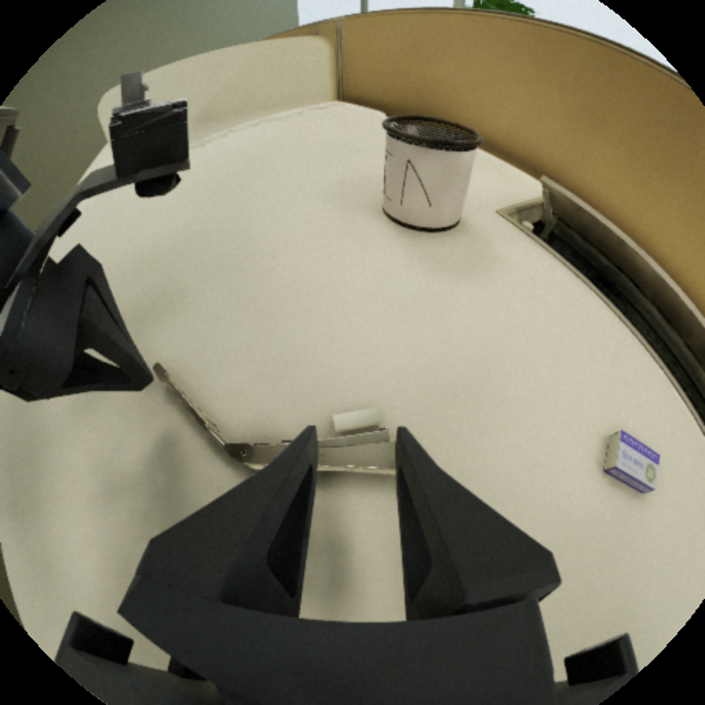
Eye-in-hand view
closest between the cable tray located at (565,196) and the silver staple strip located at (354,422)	the silver staple strip
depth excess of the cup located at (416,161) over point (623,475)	77 millimeters
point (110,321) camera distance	101 millimeters
